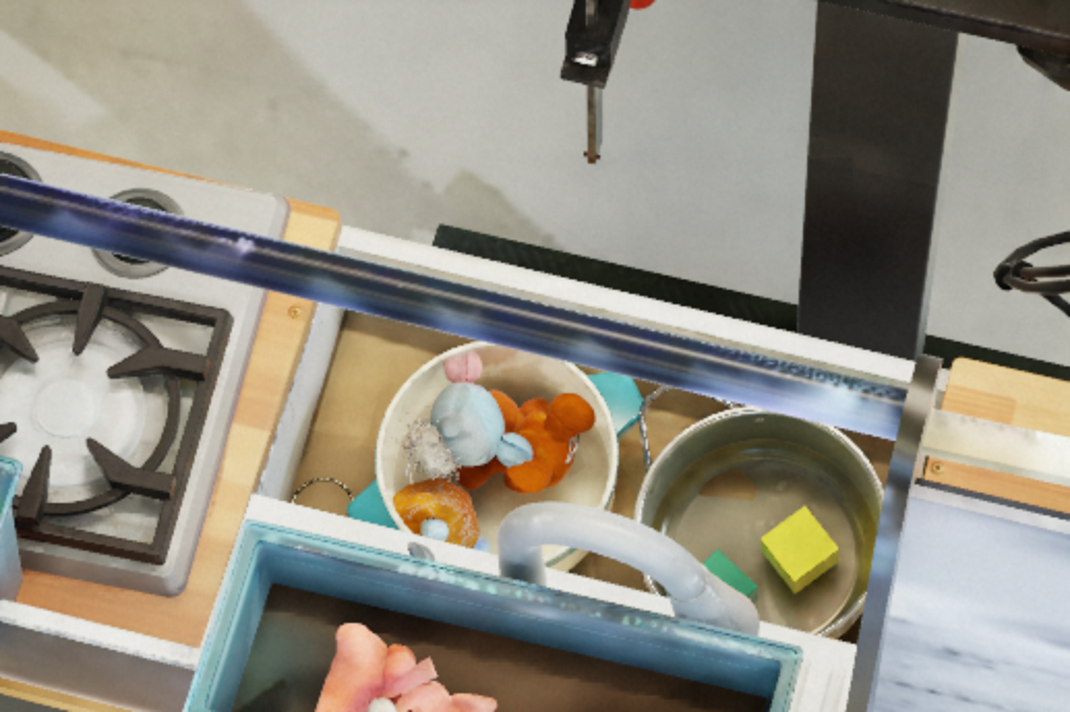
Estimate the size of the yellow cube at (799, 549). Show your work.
Real size ≈ 3.5 cm
Endpoints: (780, 523), (819, 575)
Apparent size = √((819 - 780)² + (575 - 523)²) = 65 px
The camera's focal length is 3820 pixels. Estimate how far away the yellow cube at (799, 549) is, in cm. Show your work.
Distance from the camera = focal length × real size / apparent size = 3820 × 3.5 / 65 = 205.7 cm
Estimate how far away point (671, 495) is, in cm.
201.1
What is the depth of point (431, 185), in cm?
262.2
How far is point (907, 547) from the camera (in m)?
1.482
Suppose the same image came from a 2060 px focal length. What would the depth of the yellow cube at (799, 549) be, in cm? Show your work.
Distance from the camera = focal length × real size / apparent size = 2060 × 3.5 / 65 = 110.9 cm
